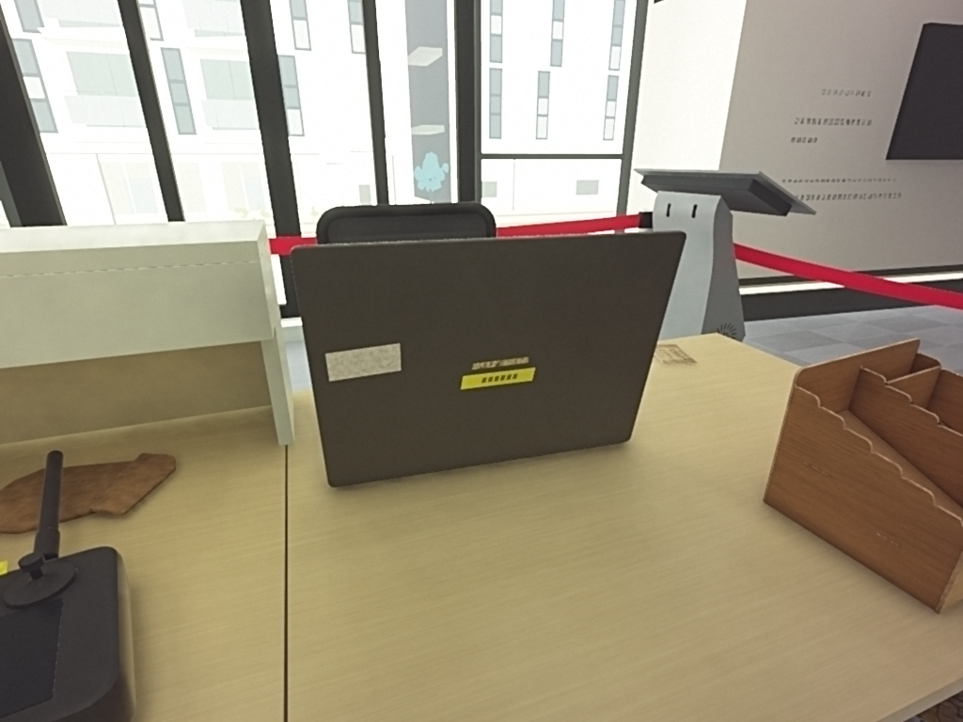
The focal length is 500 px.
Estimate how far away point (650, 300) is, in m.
0.46
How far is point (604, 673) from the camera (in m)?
0.31
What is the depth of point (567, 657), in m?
0.32
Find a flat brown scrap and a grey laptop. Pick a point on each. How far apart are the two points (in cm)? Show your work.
Flat brown scrap: pixel (78, 488), depth ≈ 48.1 cm
Grey laptop: pixel (419, 393), depth ≈ 44.7 cm
Offset in the image plane ≈ 34.7 cm
Depth offset = 48.1 − 44.7 = 3.4 cm
Distance = √(offset in the image plane² + depth offset²) = √(34.7² + 3.4²) = 34.9 cm
